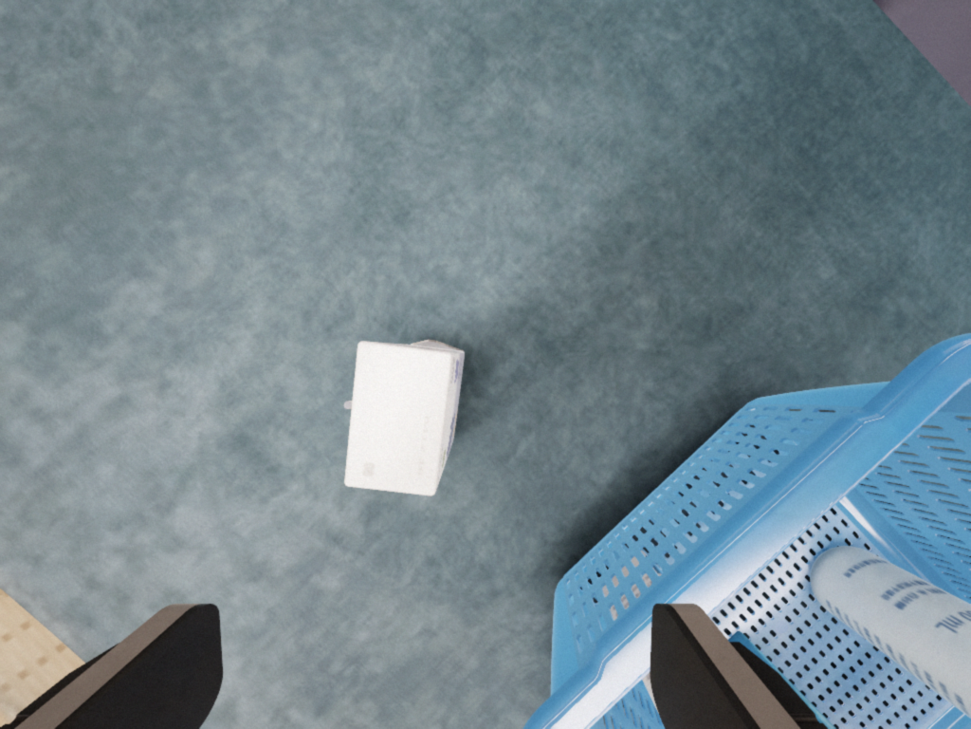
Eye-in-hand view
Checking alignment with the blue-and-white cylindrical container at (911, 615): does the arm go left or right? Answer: Right.
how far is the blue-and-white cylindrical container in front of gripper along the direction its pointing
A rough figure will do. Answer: Approximately 9 centimeters.
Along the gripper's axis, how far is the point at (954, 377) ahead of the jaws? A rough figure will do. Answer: Approximately 4 centimeters.
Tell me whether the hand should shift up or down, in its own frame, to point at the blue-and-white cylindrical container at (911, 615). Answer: Down.
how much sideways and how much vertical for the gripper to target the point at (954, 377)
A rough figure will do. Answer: Right by 18 centimeters / up by 5 centimeters.
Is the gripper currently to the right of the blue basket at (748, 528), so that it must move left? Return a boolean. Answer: False
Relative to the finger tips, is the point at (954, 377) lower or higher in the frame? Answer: Higher.
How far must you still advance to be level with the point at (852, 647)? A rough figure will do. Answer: Approximately 14 centimeters.
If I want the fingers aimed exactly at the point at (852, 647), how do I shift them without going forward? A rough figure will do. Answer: Right by 27 centimeters / down by 16 centimeters.
